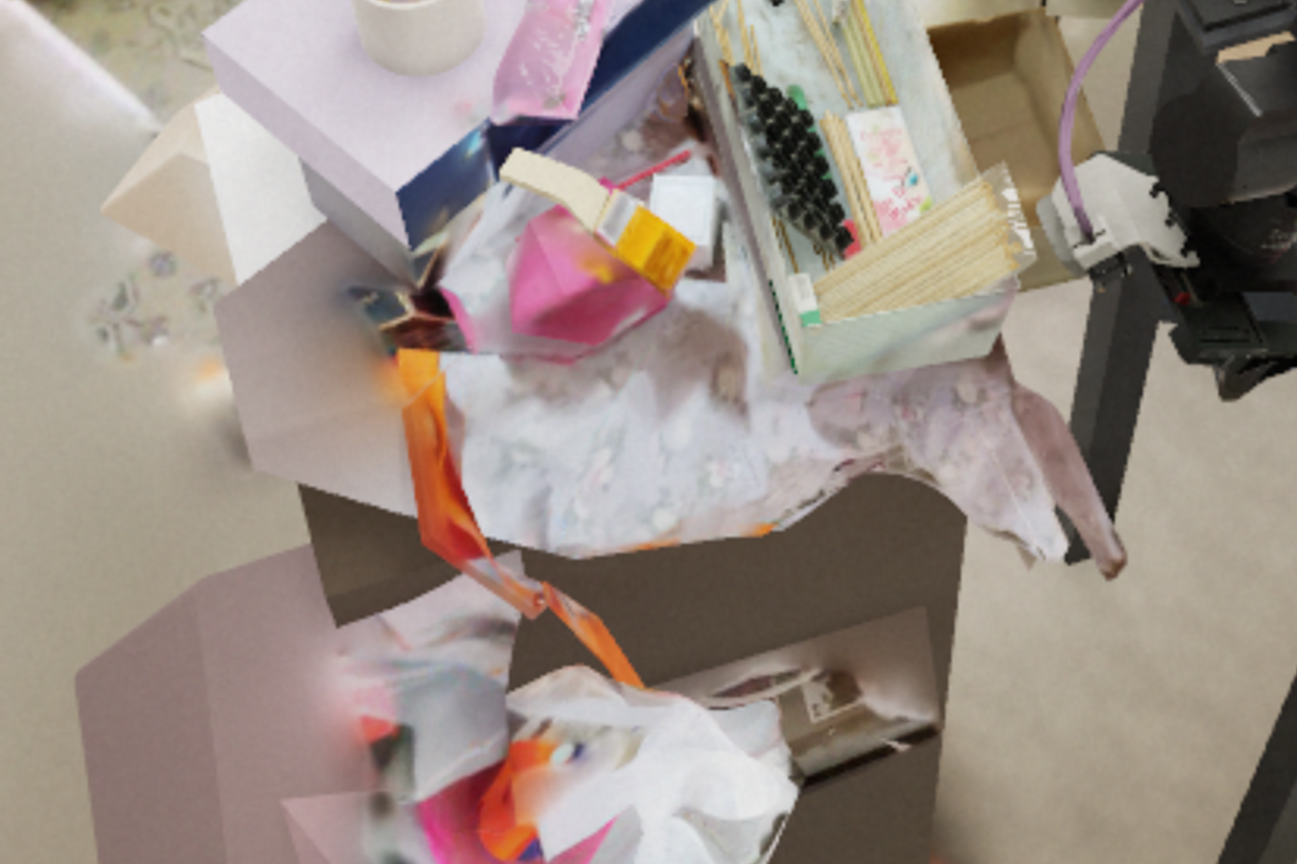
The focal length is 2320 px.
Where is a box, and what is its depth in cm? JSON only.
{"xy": [416, 168], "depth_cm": 151.6}
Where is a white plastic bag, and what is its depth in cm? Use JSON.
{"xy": [635, 793], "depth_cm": 159.5}
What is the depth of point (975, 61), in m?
3.114
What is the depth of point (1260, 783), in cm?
227.3
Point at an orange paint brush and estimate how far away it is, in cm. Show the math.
Position in the image: (529, 171)
Edges: (515, 149), (684, 271)
Size in pixels = √((684 - 515)² + (271 - 149)²) = 208 px
Physical size ≈ 13.7 cm
Depth = focal length × physical size / size in pixels = 2320 × 13.7 / 208 = 152.8 cm
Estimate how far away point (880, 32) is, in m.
1.789
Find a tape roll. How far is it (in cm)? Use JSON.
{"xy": [406, 45], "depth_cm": 153.2}
